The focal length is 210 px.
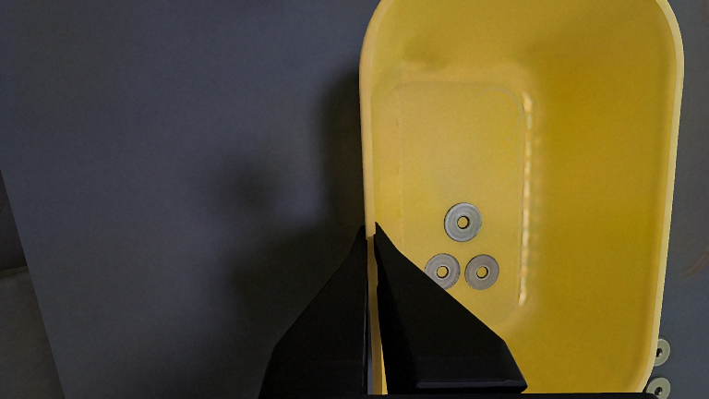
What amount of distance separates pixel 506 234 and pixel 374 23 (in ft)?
0.589

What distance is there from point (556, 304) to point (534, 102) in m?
0.159

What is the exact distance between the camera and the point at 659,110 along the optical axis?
4.30 inches

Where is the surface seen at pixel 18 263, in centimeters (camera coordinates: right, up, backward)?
(-63.5, -12.1, -39.0)

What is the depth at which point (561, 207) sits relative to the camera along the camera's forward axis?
0.504 ft

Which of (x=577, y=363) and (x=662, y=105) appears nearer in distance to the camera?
(x=662, y=105)

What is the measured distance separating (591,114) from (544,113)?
1.10 inches

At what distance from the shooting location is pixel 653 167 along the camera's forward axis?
0.113 meters

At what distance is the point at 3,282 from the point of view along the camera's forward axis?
197 millimetres

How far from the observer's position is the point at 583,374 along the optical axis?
137mm

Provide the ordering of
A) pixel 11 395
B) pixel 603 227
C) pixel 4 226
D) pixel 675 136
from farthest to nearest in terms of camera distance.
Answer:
pixel 4 226 → pixel 11 395 → pixel 603 227 → pixel 675 136

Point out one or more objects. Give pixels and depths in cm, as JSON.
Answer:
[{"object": "washer", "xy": [492, 273], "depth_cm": 17.3}]

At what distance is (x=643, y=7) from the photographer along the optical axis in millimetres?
101

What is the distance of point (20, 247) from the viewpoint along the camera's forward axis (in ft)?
1.327

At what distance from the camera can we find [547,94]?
0.154 metres

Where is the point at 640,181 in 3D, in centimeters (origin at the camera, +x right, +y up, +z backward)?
(16.2, 1.0, -11.7)

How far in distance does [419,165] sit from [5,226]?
32.29 inches

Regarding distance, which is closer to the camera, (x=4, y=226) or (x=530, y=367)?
(x=530, y=367)
